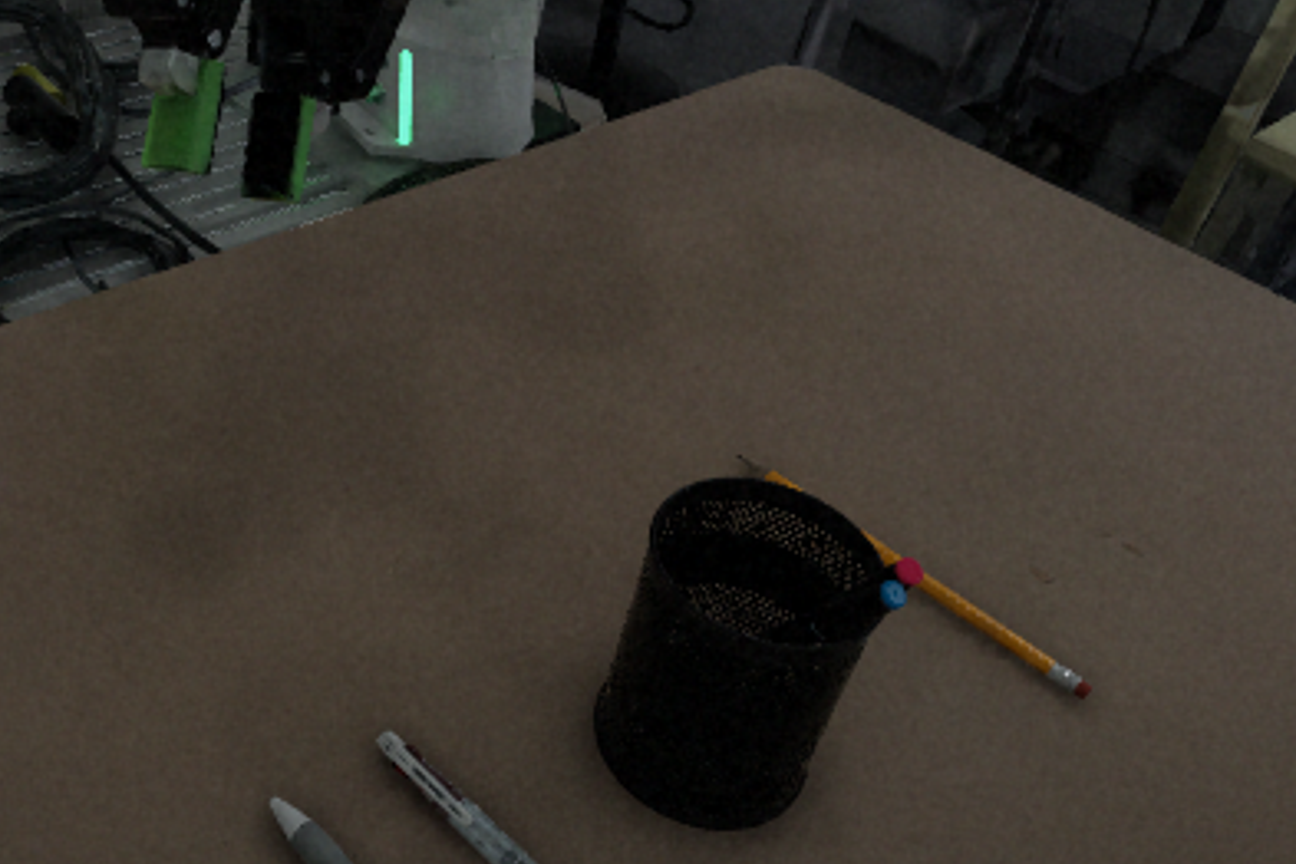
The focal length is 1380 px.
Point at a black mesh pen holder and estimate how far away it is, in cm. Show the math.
Position in the image: (756, 727)
Endpoints: (682, 824), (794, 488)
Size in pixels = sqrt((794 - 682)^2 + (824 - 488)^2) = 354 px
Actual size: about 12.7 cm
Distance = focal length * actual size / size in pixels = 1380 * 12.7 / 354 = 49.5 cm
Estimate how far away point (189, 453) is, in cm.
61.9
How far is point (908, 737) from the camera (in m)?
0.545
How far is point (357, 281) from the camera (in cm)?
74.3
